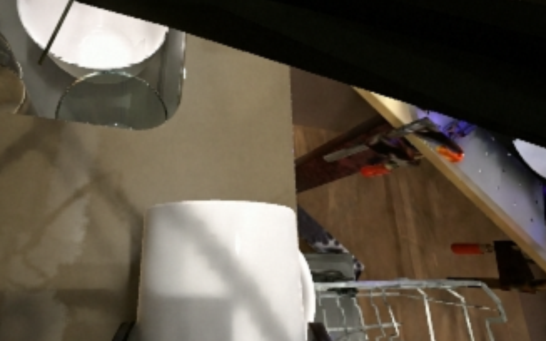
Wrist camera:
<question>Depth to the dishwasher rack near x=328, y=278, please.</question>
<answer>17.7 inches</answer>
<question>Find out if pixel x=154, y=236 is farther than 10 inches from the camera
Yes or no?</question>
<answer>no</answer>
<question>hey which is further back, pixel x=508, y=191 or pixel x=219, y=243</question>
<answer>pixel x=508, y=191</answer>
